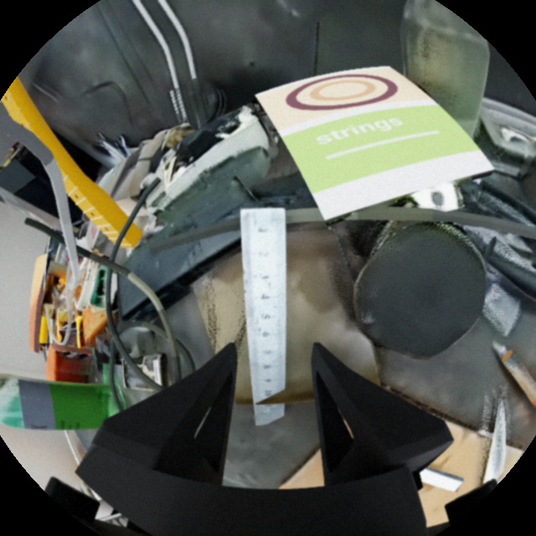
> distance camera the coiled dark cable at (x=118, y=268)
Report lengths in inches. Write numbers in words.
Five inches.
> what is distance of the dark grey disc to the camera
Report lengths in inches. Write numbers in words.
Three inches.
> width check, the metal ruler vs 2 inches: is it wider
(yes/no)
No.
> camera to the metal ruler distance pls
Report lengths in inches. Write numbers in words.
Four inches.
